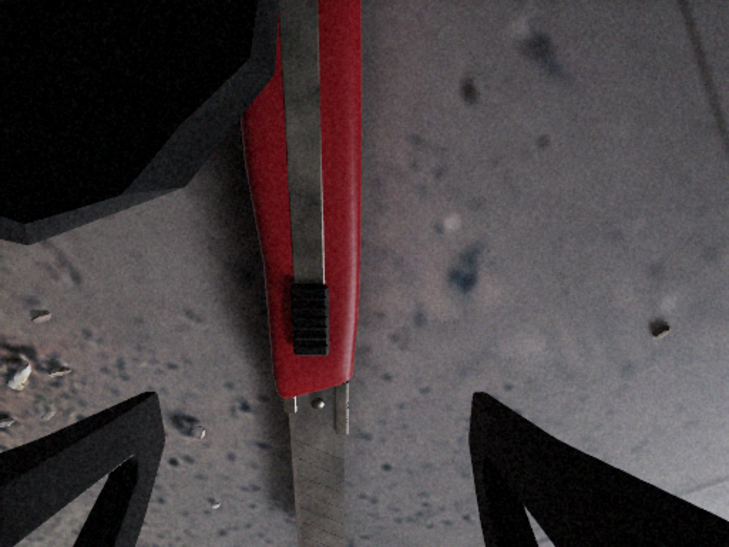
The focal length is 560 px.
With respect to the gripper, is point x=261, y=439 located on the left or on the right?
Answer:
That's left.
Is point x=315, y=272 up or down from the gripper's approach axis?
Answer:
Shift up.
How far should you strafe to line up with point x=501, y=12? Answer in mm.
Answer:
Something like 45 millimeters to the right.
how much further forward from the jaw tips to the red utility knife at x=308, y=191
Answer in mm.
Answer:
Around 39 millimeters forward.
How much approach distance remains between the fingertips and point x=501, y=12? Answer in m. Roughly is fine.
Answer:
0.05 meters along the approach axis.
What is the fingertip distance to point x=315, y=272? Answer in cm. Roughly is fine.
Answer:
About 5 centimeters from point x=315, y=272.
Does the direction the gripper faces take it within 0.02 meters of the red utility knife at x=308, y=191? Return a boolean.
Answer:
false
